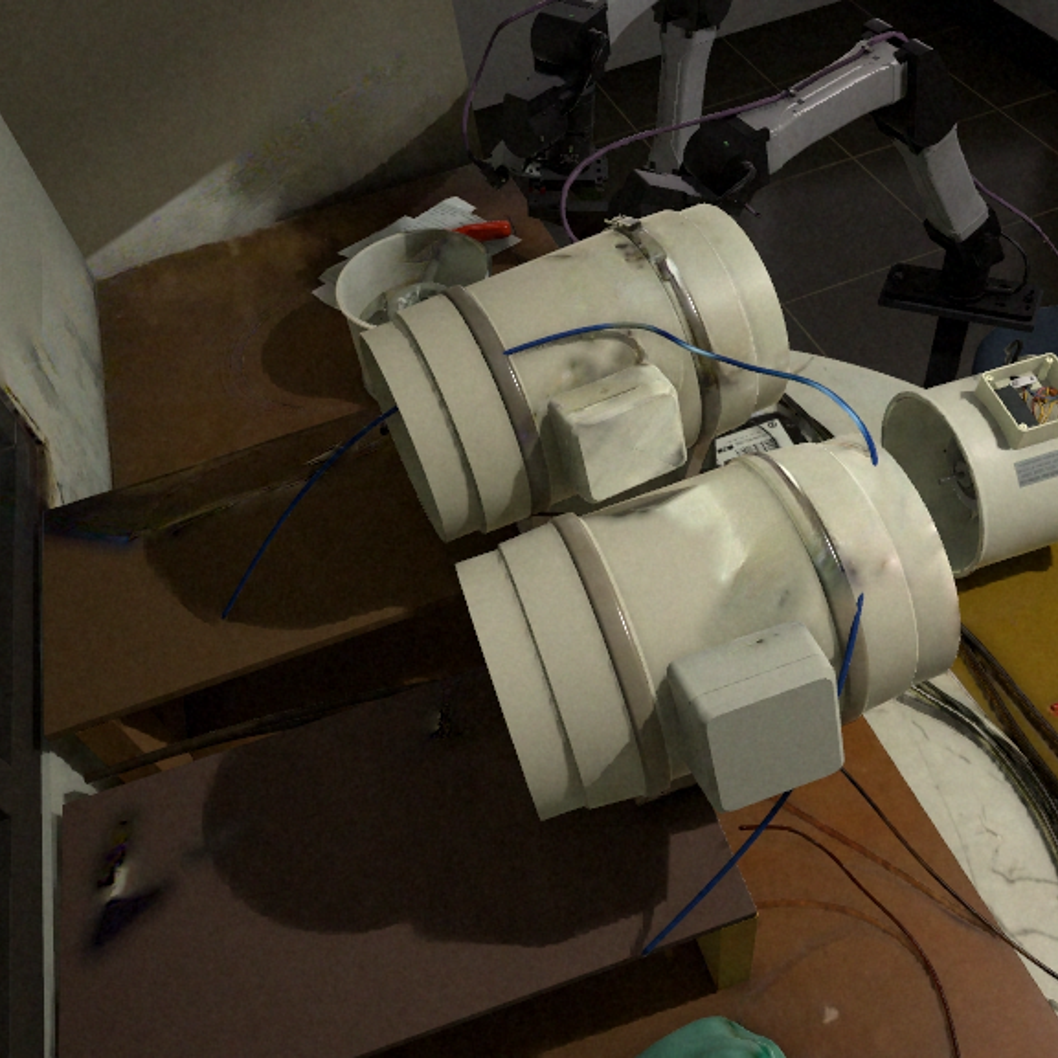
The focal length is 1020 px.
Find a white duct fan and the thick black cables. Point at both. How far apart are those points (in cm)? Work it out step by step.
White duct fan: at (634, 678), depth ≈ 63.8 cm
Thick black cables: at (979, 673), depth ≈ 106.6 cm
Gap in the image plane ≈ 39.9 cm
Depth gap = 106.6 − 63.8 = 42.8 cm
Distance = √(gap in the image plane² + depth gap²) = √(39.9² + 42.8²) = 58.5 cm
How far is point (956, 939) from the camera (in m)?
0.89
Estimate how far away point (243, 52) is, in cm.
152.5
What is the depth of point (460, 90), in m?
1.68
